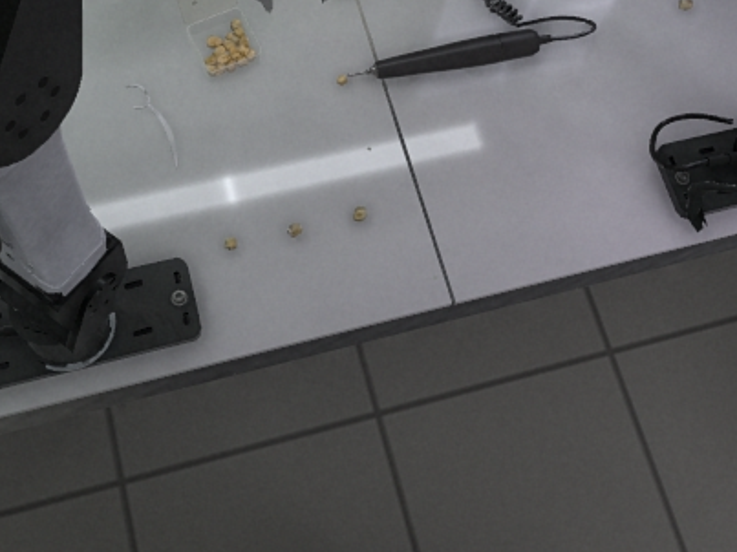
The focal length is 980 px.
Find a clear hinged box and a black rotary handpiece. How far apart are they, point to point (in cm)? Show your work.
Clear hinged box: at (209, 4), depth ≈ 86.7 cm
Black rotary handpiece: at (469, 48), depth ≈ 87.8 cm
Gap in the image plane ≈ 23.4 cm
Depth gap = 87.8 - 86.7 = 1.1 cm
Straight-line distance = sqrt(gap in the image plane^2 + depth gap^2) = sqrt(23.4^2 + 1.1^2) = 23.4 cm
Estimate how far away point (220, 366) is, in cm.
80.4
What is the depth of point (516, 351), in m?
1.592
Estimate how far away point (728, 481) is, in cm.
154.2
